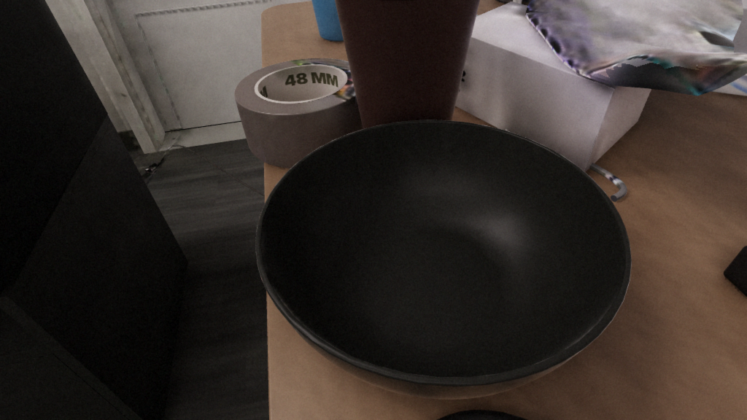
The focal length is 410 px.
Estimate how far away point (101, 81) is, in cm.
147.9
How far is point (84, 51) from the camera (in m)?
1.41
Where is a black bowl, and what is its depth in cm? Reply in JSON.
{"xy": [396, 258], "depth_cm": 25.0}
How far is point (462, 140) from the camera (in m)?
0.26
